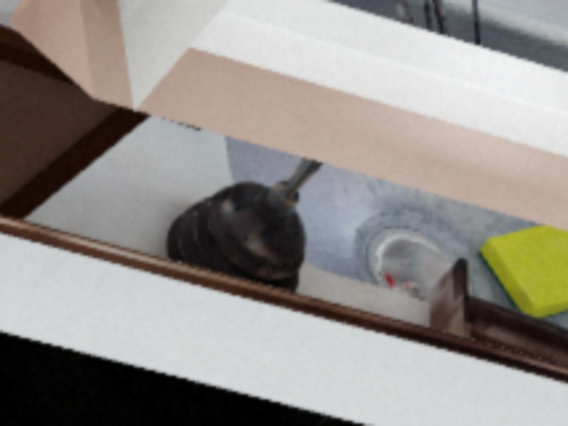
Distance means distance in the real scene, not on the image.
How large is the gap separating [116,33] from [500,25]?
913 millimetres

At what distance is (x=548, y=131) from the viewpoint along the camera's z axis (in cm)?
374.7

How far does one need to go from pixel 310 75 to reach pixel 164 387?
4.170ft

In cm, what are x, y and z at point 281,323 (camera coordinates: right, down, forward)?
(-0.2, 7.9, 398.0)

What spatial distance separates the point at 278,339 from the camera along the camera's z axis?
399.5cm

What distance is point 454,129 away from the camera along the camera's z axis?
3728 mm

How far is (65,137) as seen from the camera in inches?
150.49

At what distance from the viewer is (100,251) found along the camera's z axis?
389.7 centimetres

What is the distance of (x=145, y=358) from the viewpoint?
3.991 m

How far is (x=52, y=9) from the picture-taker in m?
3.632

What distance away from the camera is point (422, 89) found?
3.693 metres

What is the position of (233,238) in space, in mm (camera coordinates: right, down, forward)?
(-37, 18, 4013)

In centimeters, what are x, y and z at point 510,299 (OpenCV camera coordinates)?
(18.2, 7.0, 446.0)

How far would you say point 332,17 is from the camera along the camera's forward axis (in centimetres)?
366.1
